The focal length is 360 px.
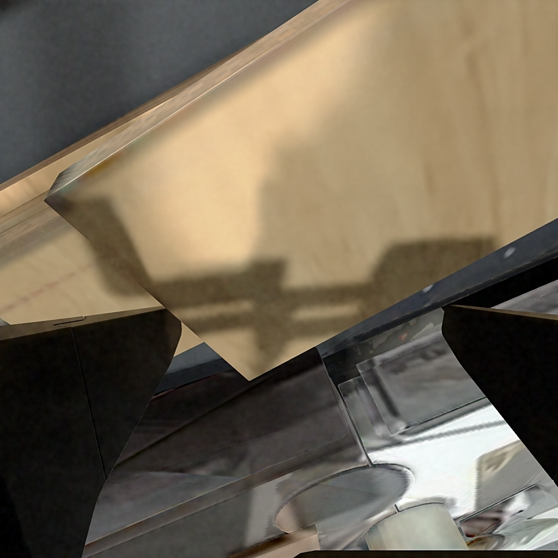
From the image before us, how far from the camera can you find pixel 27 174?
16.4 cm

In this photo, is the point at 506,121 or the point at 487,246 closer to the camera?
the point at 506,121

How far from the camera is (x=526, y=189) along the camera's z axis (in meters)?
0.11

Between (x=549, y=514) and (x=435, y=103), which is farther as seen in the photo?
(x=549, y=514)

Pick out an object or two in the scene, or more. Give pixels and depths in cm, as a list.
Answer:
- grey disc [343, 507]: 32.6 cm

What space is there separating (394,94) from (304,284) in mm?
56

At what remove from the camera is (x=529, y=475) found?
409mm

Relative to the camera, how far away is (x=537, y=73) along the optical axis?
0.09 m

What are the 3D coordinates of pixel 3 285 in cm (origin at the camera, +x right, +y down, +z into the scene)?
(-10.9, 0.2, 14.1)

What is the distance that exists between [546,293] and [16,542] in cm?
37.7

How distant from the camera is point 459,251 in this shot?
118 millimetres

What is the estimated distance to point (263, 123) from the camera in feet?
0.26

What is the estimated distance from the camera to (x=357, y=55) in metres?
0.07

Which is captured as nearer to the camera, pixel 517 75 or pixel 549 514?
pixel 517 75

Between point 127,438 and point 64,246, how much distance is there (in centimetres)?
8.5

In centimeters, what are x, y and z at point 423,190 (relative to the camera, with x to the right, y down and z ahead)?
(4.0, -2.5, 10.0)

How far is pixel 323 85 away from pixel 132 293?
0.12 metres

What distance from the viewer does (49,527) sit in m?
0.06
